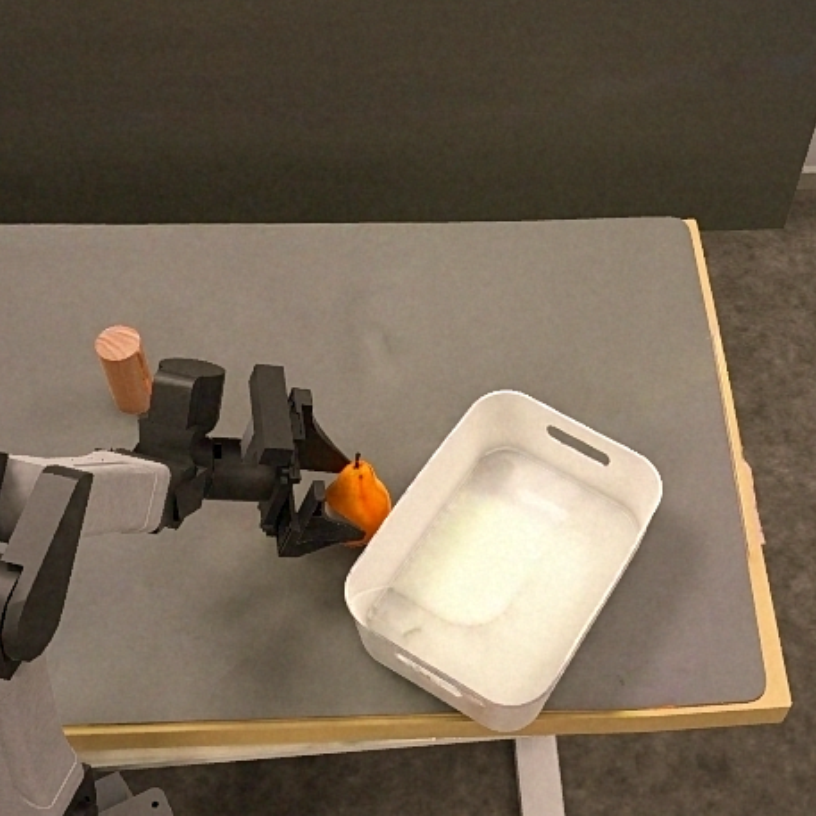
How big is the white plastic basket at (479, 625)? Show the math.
Real span ≈ 30.3 cm
Edges: (418, 685), (577, 421)
Apparent span = √((577 - 418)² + (685 - 421)²) = 308 px
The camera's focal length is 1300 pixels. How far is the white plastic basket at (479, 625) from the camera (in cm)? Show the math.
Depth = focal length × real span / apparent span = 1300 × 30.3 / 308 = 127.9 cm
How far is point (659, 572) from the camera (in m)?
1.30
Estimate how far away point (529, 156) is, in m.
2.40
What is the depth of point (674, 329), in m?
1.48
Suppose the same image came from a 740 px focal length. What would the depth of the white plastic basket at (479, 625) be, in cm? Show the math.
Depth = focal length × real span / apparent span = 740 × 30.3 / 308 = 72.8 cm
